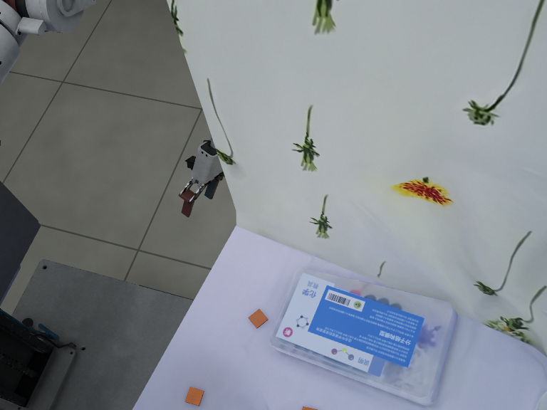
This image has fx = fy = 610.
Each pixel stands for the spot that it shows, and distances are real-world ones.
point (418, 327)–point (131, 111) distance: 1.6 m
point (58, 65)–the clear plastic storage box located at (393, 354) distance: 2.0 m
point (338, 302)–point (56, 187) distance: 1.5 m
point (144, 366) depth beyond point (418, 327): 0.4 m
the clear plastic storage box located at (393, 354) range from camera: 1.0 m
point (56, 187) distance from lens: 2.2 m
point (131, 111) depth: 2.3 m
